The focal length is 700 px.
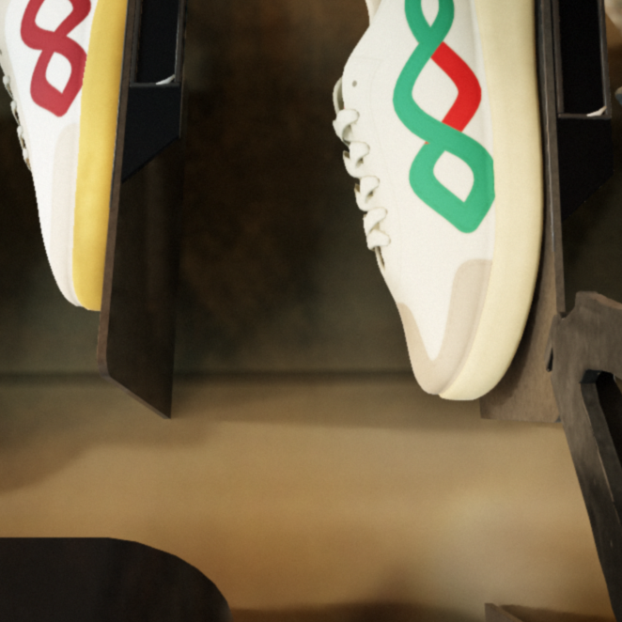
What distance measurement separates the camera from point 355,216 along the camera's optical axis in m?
0.428

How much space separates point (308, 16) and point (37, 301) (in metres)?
0.260

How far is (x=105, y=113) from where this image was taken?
310mm

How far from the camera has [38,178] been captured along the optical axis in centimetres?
32.6

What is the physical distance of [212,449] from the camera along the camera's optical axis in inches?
15.17

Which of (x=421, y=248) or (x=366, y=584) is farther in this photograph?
(x=366, y=584)

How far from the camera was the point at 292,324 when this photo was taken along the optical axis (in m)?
0.407

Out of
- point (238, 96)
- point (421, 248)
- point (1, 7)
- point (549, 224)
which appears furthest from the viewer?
point (238, 96)

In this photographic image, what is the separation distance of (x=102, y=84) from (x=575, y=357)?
0.891 ft

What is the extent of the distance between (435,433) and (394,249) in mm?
118

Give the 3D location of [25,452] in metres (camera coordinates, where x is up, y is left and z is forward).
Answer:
(-0.078, 0.157, 0.384)

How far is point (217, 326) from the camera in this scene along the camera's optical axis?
406 millimetres

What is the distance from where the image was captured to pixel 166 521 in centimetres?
37.4

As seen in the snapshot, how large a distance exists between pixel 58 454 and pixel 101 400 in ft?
0.119

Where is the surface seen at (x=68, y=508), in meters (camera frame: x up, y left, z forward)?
(-0.106, 0.130, 0.375)

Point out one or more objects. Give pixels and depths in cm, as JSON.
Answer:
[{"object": "white sneaker", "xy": [418, 128], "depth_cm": 30.9}]

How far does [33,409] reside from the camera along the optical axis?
1.283 ft

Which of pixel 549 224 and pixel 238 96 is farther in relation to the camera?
pixel 238 96
